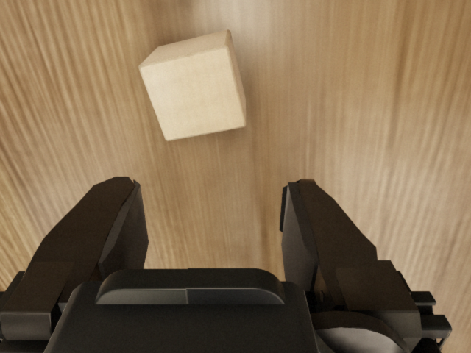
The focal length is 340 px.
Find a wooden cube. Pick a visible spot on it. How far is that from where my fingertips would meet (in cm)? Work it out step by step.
Where the fingertips would meet: pixel (215, 209), depth ≈ 11.3 cm
Wooden cube: pixel (178, 76), depth ≈ 11.5 cm
Forward = object depth − fingertip depth = 11.5 − 11.3 = 0.2 cm
Right of the fingertips ≈ -1.2 cm
Down from the fingertips ≈ -4.5 cm
Total distance = √(forward² + right² + down²) = √(0.2² + (-1.2)² + (-4.5)²) = 4.7 cm
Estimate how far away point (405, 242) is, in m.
0.192
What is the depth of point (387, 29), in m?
0.133
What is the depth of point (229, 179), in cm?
17.2
